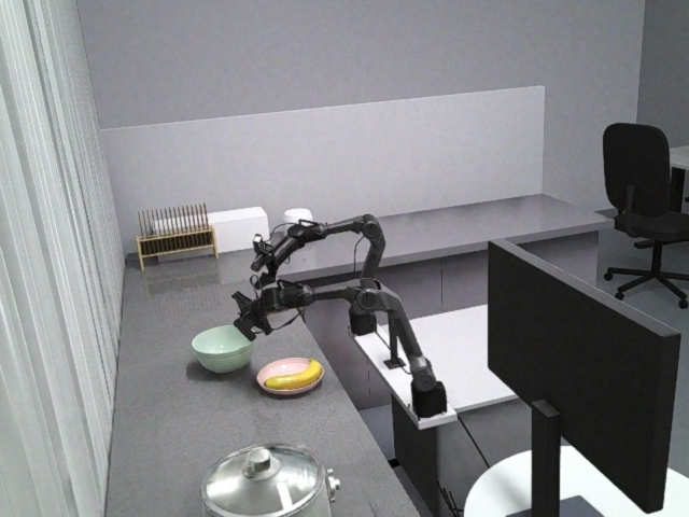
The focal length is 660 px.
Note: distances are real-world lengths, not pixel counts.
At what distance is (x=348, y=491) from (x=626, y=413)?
61.2cm

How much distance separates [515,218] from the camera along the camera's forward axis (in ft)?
10.80

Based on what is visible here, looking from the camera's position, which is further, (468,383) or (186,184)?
(186,184)

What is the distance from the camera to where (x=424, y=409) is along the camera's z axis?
1825 millimetres

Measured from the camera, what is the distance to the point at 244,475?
1226 millimetres

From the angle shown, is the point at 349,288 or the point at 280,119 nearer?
the point at 349,288

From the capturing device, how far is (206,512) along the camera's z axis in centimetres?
120.6

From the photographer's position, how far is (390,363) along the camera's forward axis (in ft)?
7.02

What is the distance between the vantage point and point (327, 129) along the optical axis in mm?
3273

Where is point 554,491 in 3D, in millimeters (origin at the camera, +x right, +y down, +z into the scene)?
(423, 468, 1323)

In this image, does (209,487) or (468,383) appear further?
(468,383)

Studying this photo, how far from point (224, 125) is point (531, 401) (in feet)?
7.23

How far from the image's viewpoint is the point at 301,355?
6.646 feet

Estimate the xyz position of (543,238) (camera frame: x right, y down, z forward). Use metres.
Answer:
(0.924, -0.093, 3.063)

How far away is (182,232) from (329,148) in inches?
34.20

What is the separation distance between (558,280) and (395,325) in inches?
24.63

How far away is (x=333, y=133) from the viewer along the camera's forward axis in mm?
3285

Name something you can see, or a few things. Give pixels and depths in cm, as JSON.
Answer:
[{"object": "pot lid", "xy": [298, 473], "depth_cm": 123.8}, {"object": "monitor", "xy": [601, 374], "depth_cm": 112.4}, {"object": "green bowl", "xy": [223, 340], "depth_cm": 204.9}, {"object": "pink plate", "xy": [286, 363], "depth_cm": 195.0}, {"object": "banana", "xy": [277, 382], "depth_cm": 179.5}]
